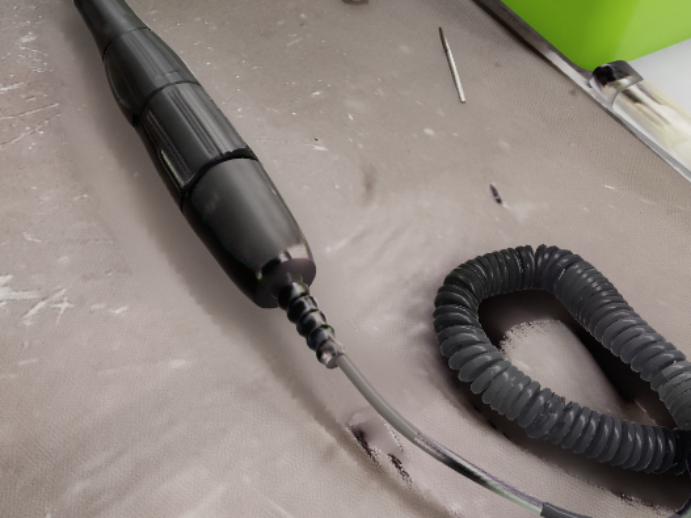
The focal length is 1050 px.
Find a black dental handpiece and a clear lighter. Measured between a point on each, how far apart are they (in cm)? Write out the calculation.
Black dental handpiece: pixel (171, 92), depth ≈ 33.2 cm
Clear lighter: pixel (686, 139), depth ≈ 40.2 cm
Gap across the image ≈ 18.2 cm
Depth gap = 40.2 − 33.2 = 7.0 cm
Straight-line distance = √(gap across the image² + depth gap²) = √(18.2² + 7.0²) = 19.5 cm
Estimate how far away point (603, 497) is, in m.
0.29
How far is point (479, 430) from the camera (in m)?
0.30
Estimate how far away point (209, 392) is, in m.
0.29
